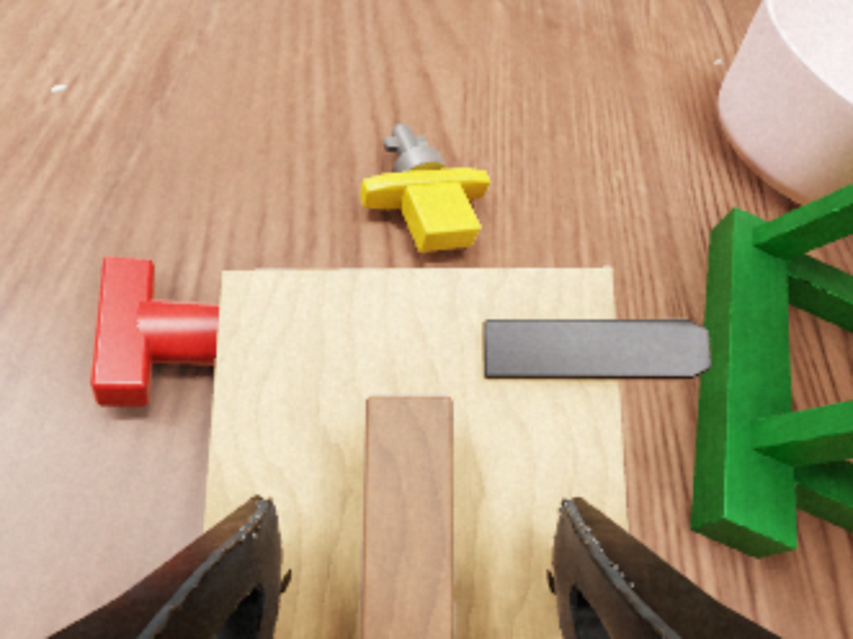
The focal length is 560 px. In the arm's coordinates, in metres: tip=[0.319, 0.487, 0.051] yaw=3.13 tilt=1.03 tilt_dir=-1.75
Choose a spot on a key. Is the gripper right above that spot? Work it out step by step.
Key: at (124, 367)
Where the gripper would land: (404, 540)
Error right in the picture ~ -0.062 m
Error up in the picture ~ 0.038 m
Picture right, in the arm's axes = (cos(yaw), sin(yaw)) = (cos(3.13), sin(3.13)) = (-1.000, 0.012)
Picture up, in the arm's axes = (-sin(yaw), cos(yaw)) = (-0.012, -1.000)
Move = error right * picture right + error up * picture up = -0.062 * (-1.000, 0.012) + 0.038 * (-0.012, -1.000) = (0.062, -0.039) m
Target = tip + move = (0.319, 0.487) + (0.062, -0.039) = (0.381, 0.448) m
Length of the move = sqrt(0.062**2 + (-0.039)**2) = 0.073 m
Lined up (within 0.02 m)? 0.073 >= 0.02, so no
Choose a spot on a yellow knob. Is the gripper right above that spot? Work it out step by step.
Yellow knob: at (426, 212)
Where the gripper would land: (404, 540)
Error right in the picture ~ 0.010 m
Error up in the picture ~ 0.107 m
Picture right, in the arm's axes = (cos(yaw), sin(yaw)) = (cos(3.13), sin(3.13)) = (-1.000, 0.012)
Picture up, in the arm's axes = (-sin(yaw), cos(yaw)) = (-0.012, -1.000)
Move = error right * picture right + error up * picture up = 0.010 * (-1.000, 0.012) + 0.107 * (-0.012, -1.000) = (-0.011, -0.107) m
Target = tip + move = (0.319, 0.487) + (-0.011, -0.107) = (0.308, 0.380) m
Length of the move = sqrt((-0.011)**2 + (-0.107)**2) = 0.108 m
Lined up (within 0.02 m)? 0.108 >= 0.02, so no
